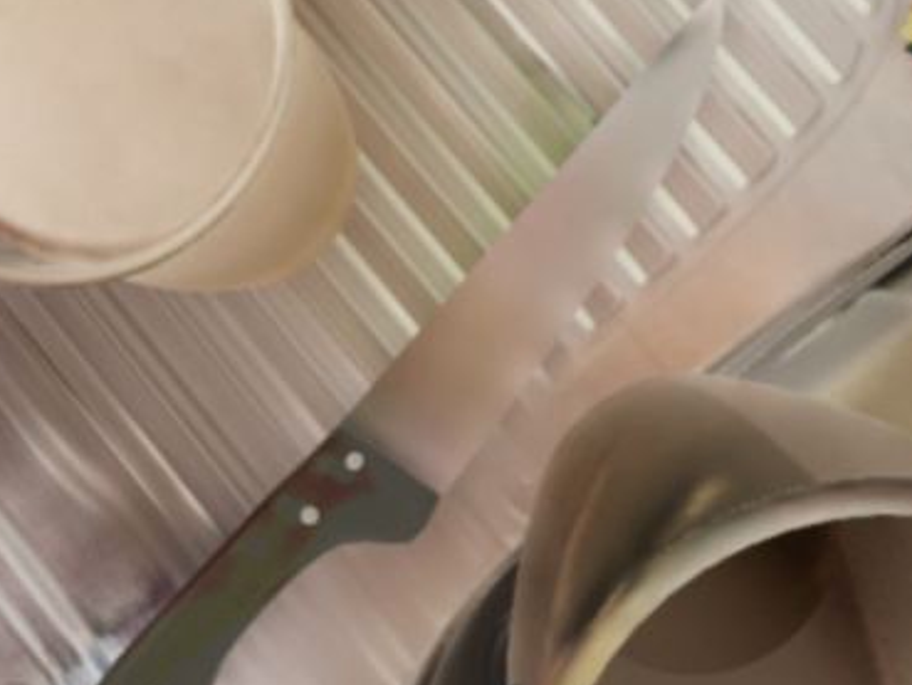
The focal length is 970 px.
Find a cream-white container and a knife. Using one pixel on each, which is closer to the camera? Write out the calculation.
Cream-white container: pixel (25, 110), depth ≈ 25.0 cm
Knife: pixel (381, 451), depth ≈ 33.7 cm
Depths: 25.0 < 33.7
Closer to the camera: cream-white container
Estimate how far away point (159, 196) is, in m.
0.247
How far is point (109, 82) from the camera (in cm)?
25.0
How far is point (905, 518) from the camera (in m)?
0.157
